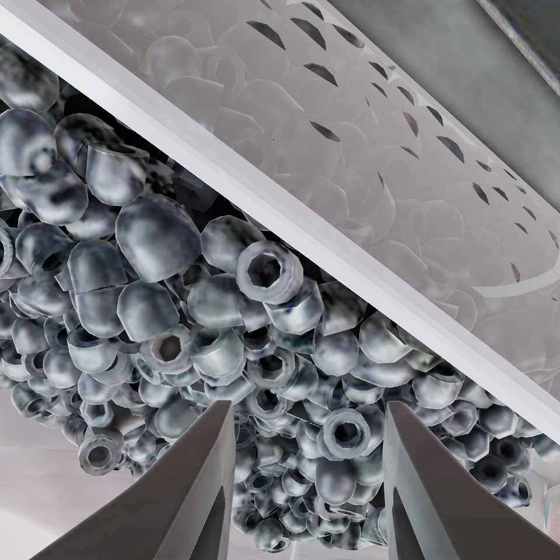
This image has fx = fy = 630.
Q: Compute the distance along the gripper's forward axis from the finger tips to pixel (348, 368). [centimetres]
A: 4.9 centimetres.
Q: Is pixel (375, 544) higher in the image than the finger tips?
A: No.
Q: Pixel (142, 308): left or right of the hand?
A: Left.
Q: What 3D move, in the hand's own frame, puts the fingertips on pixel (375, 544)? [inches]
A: 0.9 inches right, then 4.5 inches down, then 2.5 inches forward.
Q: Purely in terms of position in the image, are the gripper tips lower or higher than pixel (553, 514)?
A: Higher.
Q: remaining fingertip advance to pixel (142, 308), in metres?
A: 0.039 metres.
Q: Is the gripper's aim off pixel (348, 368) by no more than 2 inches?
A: Yes.
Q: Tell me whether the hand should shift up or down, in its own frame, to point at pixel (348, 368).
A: Down.
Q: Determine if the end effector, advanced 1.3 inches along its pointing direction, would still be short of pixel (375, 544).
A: Yes.
